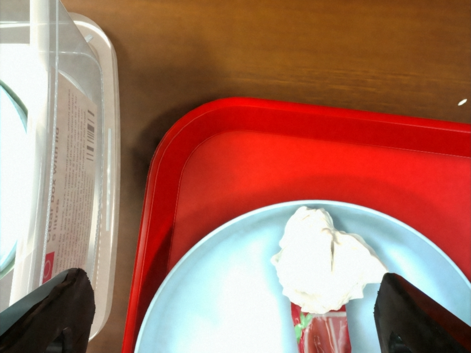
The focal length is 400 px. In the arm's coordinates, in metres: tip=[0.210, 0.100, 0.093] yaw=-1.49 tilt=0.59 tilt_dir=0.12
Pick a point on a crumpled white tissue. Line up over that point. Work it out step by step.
Crumpled white tissue: at (321, 269)
Spot straight below the gripper: (238, 241)
Gap right in the picture ≈ 0.039 m
Gap up in the picture ≈ -0.008 m
Picture right, in the arm's axes = (cos(yaw), sin(yaw)) = (cos(-1.49), sin(-1.49)) = (0.081, -0.997)
Picture up, in the arm's axes = (-sin(yaw), cos(yaw)) = (0.997, 0.081)
Move = gap right · picture right + gap up · picture up = 0.039 · (0.081, -0.997) + (-0.008) · (0.997, 0.081) = (-0.005, -0.040) m
Goal = tip + move = (0.210, 0.100) + (-0.005, -0.040) = (0.205, 0.060) m
Length of the move = √((-0.005)² + (-0.040)²) = 0.040 m
Lined up before the move (within 0.02 m)? 0.040 ≥ 0.02, so no
